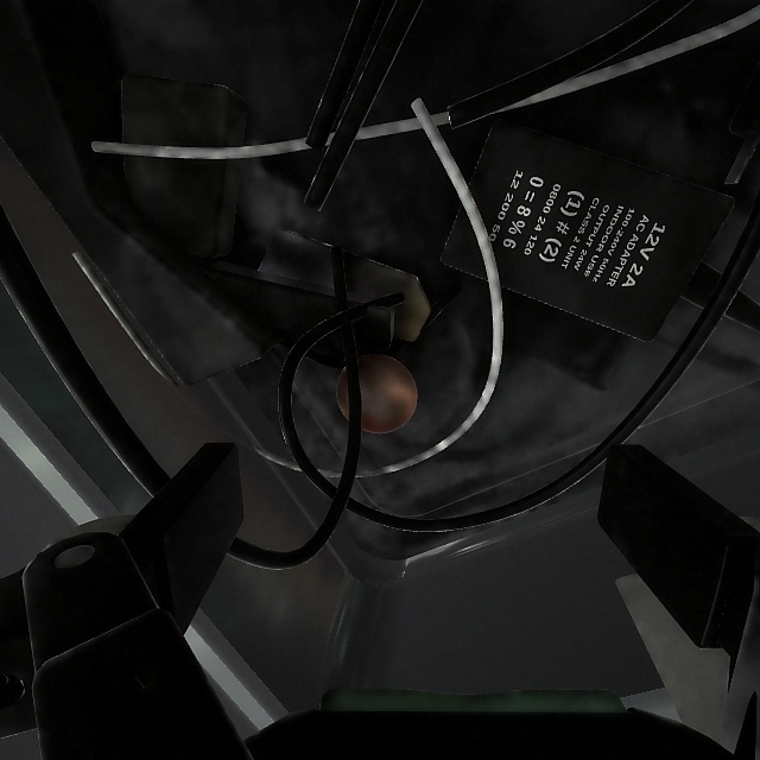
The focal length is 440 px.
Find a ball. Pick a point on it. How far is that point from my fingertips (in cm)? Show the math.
Where the fingertips would meet: at (412, 454), depth ≈ 11.8 cm
Ball: at (378, 396), depth ≈ 16.9 cm
Forward = object depth - fingertip depth = 16.9 - 11.8 = 5.1 cm
Right of the fingertips ≈ -0.9 cm
Down from the fingertips ≈ -1.4 cm
Total distance = √(forward² + right² + down²) = √(5.1² + (-0.9)² + (-1.4)²) = 5.4 cm
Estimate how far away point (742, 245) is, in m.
0.114
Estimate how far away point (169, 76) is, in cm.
18.1
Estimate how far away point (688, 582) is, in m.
0.075
